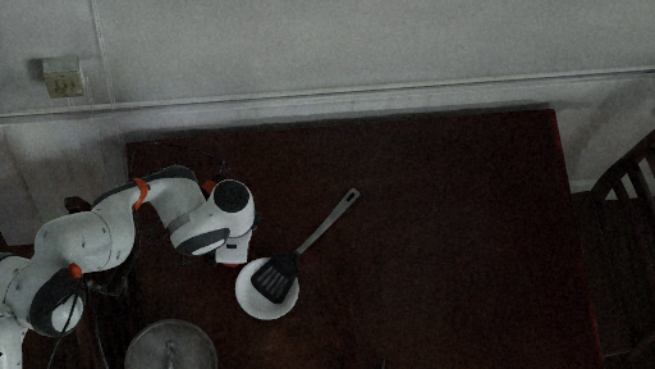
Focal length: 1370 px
The picture puts the slotted spatula at x=289, y=270 at a depth of 2.98 m.
The camera depth at the white bowl at x=260, y=306 is 2.99 m.
Pixel x=283, y=219 and the white bowl at x=260, y=306 are 0.21 m apart.
Pixel x=4, y=108 appears at a camera distance of 2.93 m.
